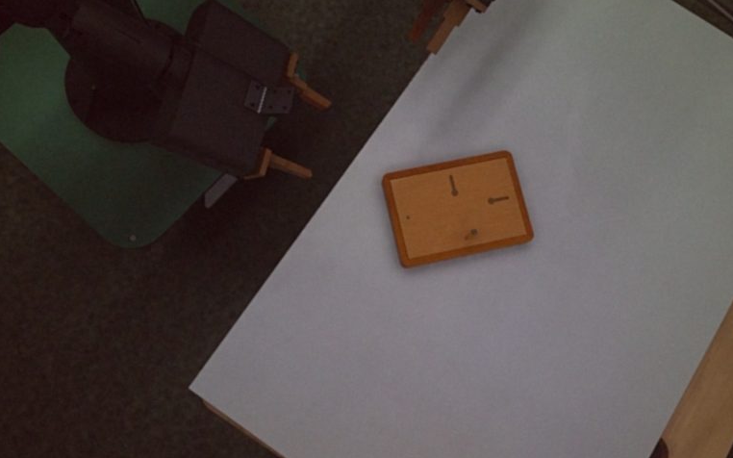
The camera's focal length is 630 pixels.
The spot at <213, 25> sits 574 millimeters from the camera.
From the lens, the spot at <241, 294> is about 1360 millimeters away.
Comparing the spot at <480, 31> with the spot at <62, 382>, the object at greater depth is the spot at <62, 382>.
From the camera, the spot at <46, 48> is more distant than the spot at <250, 55> by 599 millimeters.
Taking depth into account, the spot at <304, 254> and the spot at <241, 294> are 619 millimeters apart.
